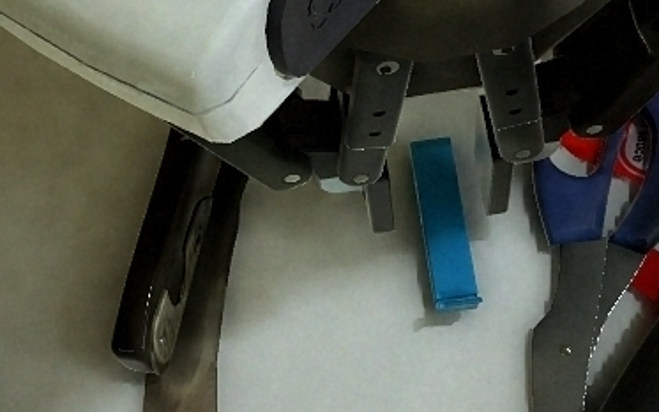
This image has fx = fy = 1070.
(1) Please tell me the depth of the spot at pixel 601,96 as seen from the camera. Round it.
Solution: Measured from the camera, the spot at pixel 601,96 is 27 centimeters away.
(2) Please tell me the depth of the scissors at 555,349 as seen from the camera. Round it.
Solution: Measured from the camera, the scissors at 555,349 is 32 centimeters away.
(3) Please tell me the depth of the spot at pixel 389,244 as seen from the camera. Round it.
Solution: Measured from the camera, the spot at pixel 389,244 is 34 centimeters away.
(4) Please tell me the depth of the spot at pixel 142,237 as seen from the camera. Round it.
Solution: Measured from the camera, the spot at pixel 142,237 is 32 centimeters away.
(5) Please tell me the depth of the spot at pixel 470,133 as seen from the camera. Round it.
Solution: Measured from the camera, the spot at pixel 470,133 is 36 centimeters away.
